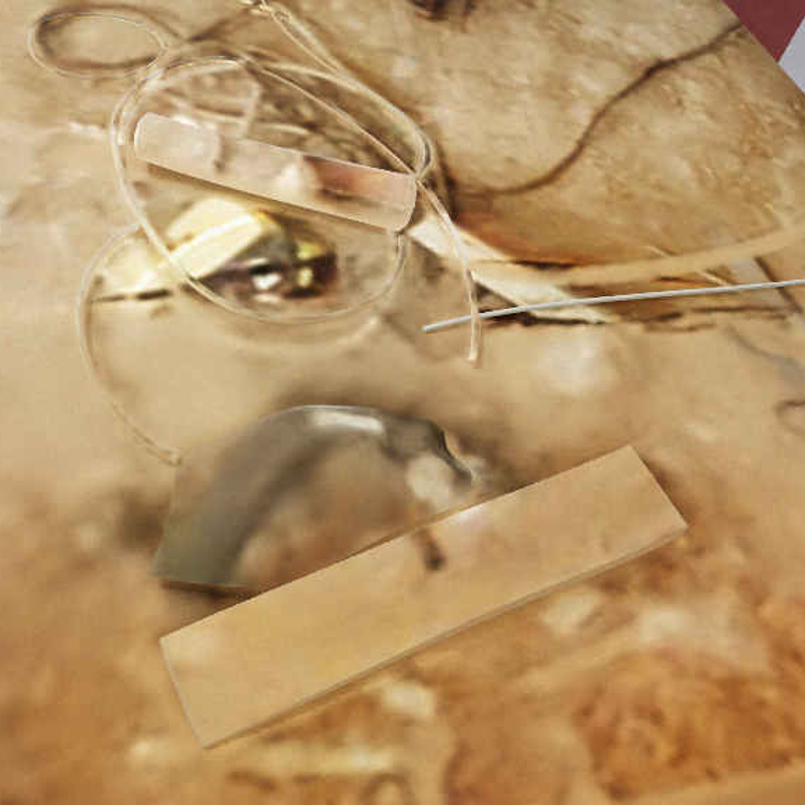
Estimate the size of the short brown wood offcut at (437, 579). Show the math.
True size ≈ 41.5 cm
Edges: (179, 694), (656, 483)
Size in pixels = sqrt((656 - 179)^2 + (694 - 483)^2) = 522 px
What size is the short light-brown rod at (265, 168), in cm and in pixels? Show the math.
True size ≈ 27.2 cm
Edges: (134, 135), (414, 206)
Size in pixels = sqrt((414 - 134)^2 + (206 - 135)^2) = 289 px
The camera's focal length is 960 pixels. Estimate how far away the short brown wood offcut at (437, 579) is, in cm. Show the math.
Distance from the camera = focal length * true size / size in pixels = 960 * 41.5 / 522 = 76.3 cm
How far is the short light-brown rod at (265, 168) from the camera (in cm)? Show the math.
Distance from the camera = focal length * true size / size in pixels = 960 * 27.2 / 289 = 90.4 cm
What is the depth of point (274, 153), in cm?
92.1
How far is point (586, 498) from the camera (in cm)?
79.3
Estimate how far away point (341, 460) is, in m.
0.74
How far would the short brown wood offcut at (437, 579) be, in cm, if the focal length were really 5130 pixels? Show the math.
Distance from the camera = focal length * true size / size in pixels = 5130 * 41.5 / 522 = 407.8 cm
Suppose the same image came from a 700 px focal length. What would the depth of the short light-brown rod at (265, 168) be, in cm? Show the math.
Distance from the camera = focal length * true size / size in pixels = 700 * 27.2 / 289 = 65.9 cm
